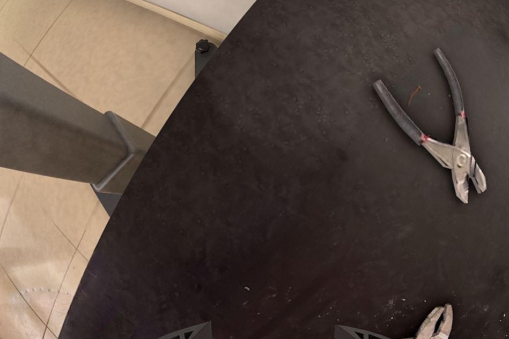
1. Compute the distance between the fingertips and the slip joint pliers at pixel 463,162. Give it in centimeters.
roughly 23.1 cm
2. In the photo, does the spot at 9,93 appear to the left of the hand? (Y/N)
Y
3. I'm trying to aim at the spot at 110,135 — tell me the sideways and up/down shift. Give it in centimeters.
26.9 cm left, 16.2 cm up
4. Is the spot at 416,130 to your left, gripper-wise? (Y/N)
N
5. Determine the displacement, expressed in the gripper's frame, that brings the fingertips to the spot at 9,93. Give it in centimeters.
26.7 cm left, 17.2 cm up, 1.8 cm forward
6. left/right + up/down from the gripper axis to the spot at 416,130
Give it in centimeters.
13.5 cm right, 14.2 cm up
